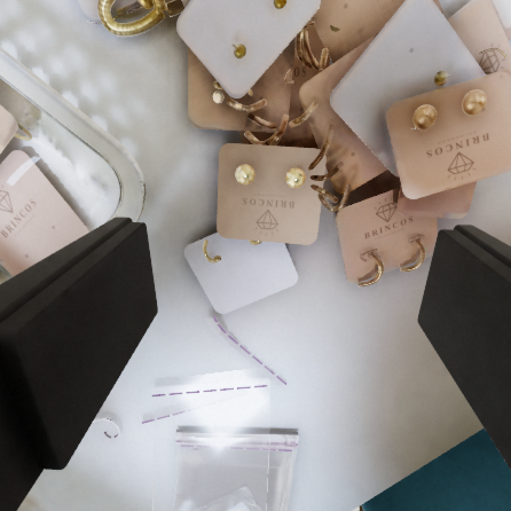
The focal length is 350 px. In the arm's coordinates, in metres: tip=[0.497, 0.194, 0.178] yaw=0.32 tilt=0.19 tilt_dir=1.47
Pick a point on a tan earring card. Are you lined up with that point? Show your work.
Tan earring card: pixel (273, 198)
Going straight down, the gripper lands at: (266, 219)
Gap right in the picture ≈ 0.003 m
Gap up in the picture ≈ 0.010 m
Picture right, in the arm's axes = (cos(yaw), sin(yaw)) = (cos(0.32), sin(0.32)) = (0.949, 0.315)
Picture up, in the arm's axes = (-sin(yaw), cos(yaw)) = (-0.315, 0.949)
Move = gap right × picture right + gap up × picture up = 0.003 × (0.949, 0.315) + 0.010 × (-0.315, 0.949) = (0.000, 0.010) m
New position = tip + move = (0.497, 0.194) + (0.000, 0.010) = (0.497, 0.204) m
Length of the move = √(0.000² + 0.010²) = 0.010 m
Lined up (within 0.02 m)? 0.010 < 0.02, so yes
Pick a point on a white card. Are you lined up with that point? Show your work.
White card: pixel (223, 31)
Going straight down, the gripper lands at: (266, 219)
Gap right in the picture ≈ -0.019 m
Gap up in the picture ≈ 0.076 m
Picture right, in the arm's axes = (cos(yaw), sin(yaw)) = (cos(0.32), sin(0.32)) = (0.949, 0.315)
Picture up, in the arm's axes = (-sin(yaw), cos(yaw)) = (-0.315, 0.949)
Move = gap right × picture right + gap up × picture up = -0.019 × (0.949, 0.315) + 0.076 × (-0.315, 0.949) = (-0.042, 0.066) m
New position = tip + move = (0.497, 0.194) + (-0.042, 0.066) = (0.455, 0.260) m
Length of the move = √((-0.042)² + 0.066²) = 0.078 m
Lined up (within 0.02 m)? 0.078 ≥ 0.02, so no
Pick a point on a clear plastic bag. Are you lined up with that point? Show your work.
Clear plastic bag: pixel (193, 433)
Going straight down, the gripper lands at: (266, 219)
Gap right in the picture ≈ -0.040 m
Gap up in the picture ≈ -0.128 m
Picture right, in the arm's axes = (cos(yaw), sin(yaw)) = (cos(0.32), sin(0.32)) = (0.949, 0.315)
Picture up, in the arm's axes = (-sin(yaw), cos(yaw)) = (-0.315, 0.949)
Move = gap right × picture right + gap up × picture up = -0.040 × (0.949, 0.315) + (-0.128) × (-0.315, 0.949) = (0.002, -0.134) m
New position = tip + move = (0.497, 0.194) + (0.002, -0.134) = (0.499, 0.060) m
Length of the move = √(0.002² + (-0.134)²) = 0.134 m
Lined up (within 0.02 m)? 0.134 ≥ 0.02, so no
